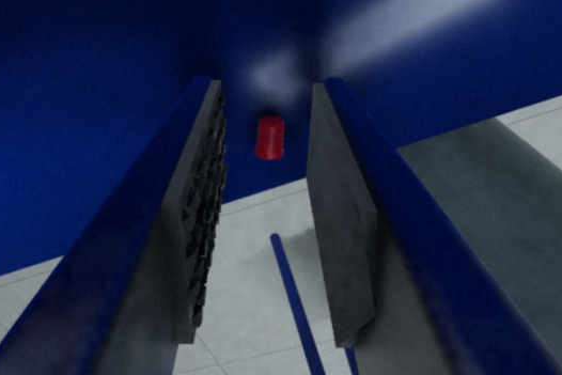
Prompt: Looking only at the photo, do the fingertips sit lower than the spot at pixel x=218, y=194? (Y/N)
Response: N

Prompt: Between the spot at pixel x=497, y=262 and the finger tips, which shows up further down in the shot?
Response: the spot at pixel x=497, y=262

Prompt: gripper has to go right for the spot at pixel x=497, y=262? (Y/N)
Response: Y

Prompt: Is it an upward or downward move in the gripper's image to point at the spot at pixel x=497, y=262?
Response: down

